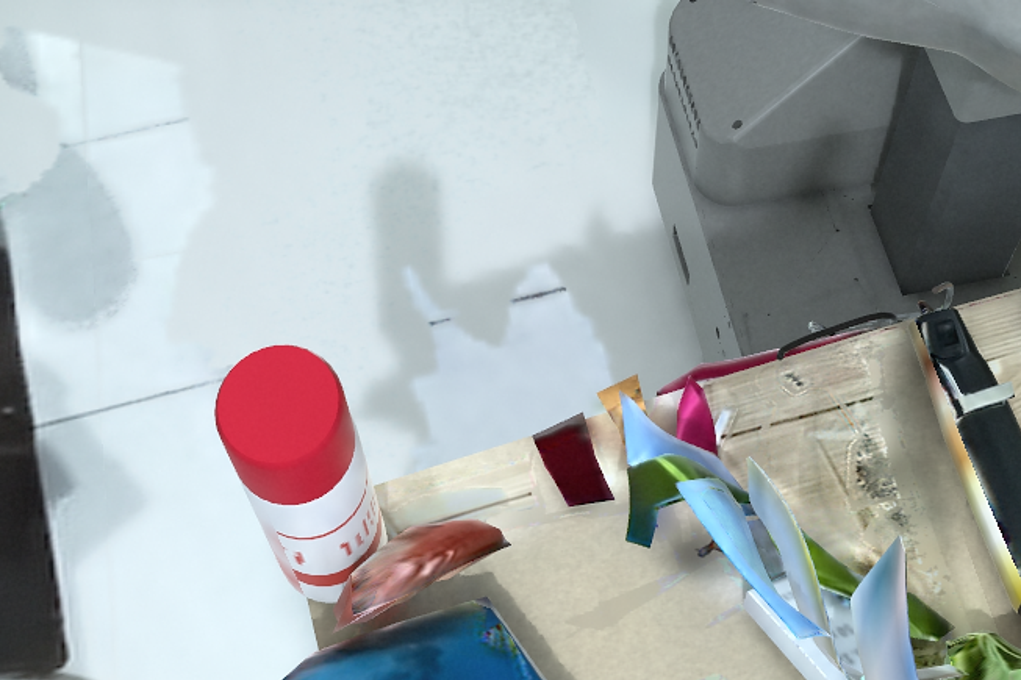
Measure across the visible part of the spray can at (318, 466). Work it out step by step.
Physical span ≈ 6.1 cm
Edge pixels: (247, 495), (362, 449)
Apparent span = √((362 − 247)² + (495 − 449)²) = 124 px
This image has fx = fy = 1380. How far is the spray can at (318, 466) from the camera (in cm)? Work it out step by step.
Distance = focal length × physical span ÷ apparent span = 1380 × 6.1 ÷ 124 = 67.9 cm
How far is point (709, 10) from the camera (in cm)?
151.0
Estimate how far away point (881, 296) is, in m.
1.486
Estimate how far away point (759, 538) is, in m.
0.772
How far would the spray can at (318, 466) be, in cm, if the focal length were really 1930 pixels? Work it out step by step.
Distance = focal length × physical span ÷ apparent span = 1930 × 6.1 ÷ 124 = 94.9 cm
